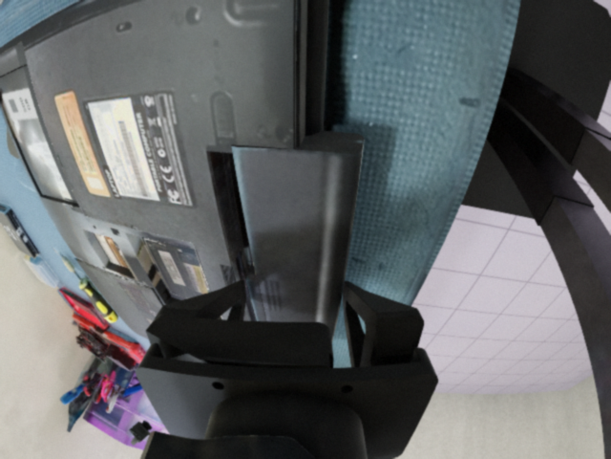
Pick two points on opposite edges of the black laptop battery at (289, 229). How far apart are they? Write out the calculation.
Actual span ≈ 5.2 cm
Opposite edges: (245, 224), (351, 237)
Span in the image = √((351 − 245)² + (237 − 224)²) = 107 px
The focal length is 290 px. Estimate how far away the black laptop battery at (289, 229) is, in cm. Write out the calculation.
Distance = focal length × actual span / span in the image = 290 × 5.2 / 107 = 14.1 cm
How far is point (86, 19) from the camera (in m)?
0.080
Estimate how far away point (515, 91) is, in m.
0.359
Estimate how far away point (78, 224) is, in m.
0.193
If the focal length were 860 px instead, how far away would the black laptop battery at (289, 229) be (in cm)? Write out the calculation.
Distance = focal length × actual span / span in the image = 860 × 5.2 / 107 = 41.8 cm
